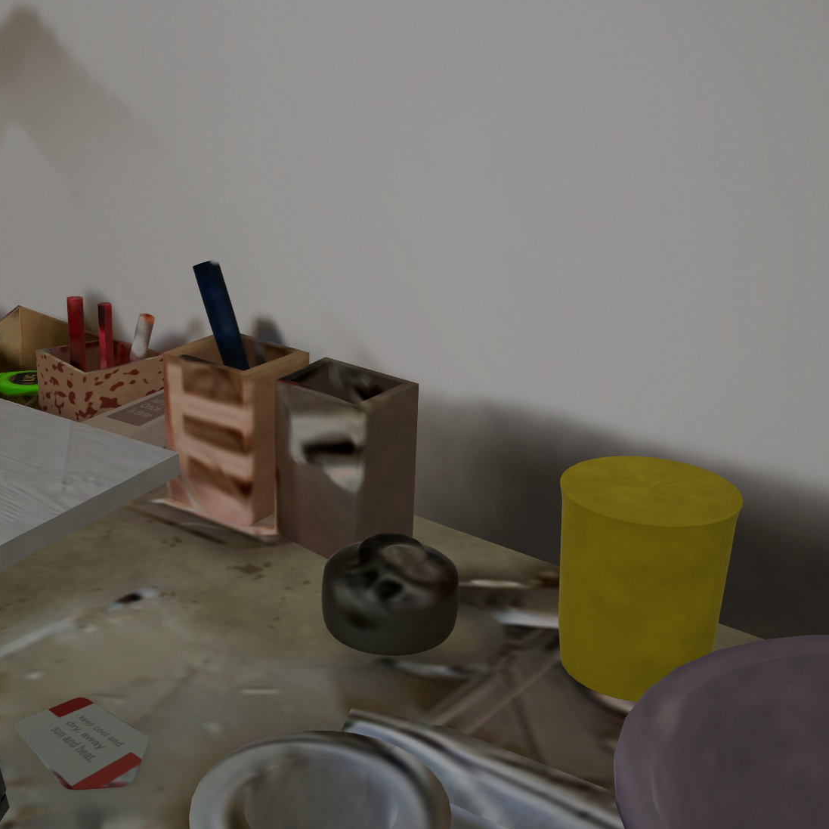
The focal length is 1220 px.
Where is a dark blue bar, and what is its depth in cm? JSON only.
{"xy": [225, 314], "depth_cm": 100.3}
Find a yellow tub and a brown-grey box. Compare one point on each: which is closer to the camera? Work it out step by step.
Yellow tub: at (650, 519), depth ≈ 69.9 cm
Brown-grey box: at (369, 453), depth ≈ 87.6 cm
Compare the depths: 69.9 < 87.6
Closer: yellow tub
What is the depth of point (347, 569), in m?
0.794
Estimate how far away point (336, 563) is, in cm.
80.5
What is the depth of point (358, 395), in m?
0.948
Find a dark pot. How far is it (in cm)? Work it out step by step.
Pixel: (382, 594)
Opposite edges: (321, 594), (459, 594)
Apparent size = 459 − 321 = 138 px
True size ≈ 9.0 cm
Depth = focal length × true size / apparent size = 1220 × 9.0 / 138 = 79.6 cm
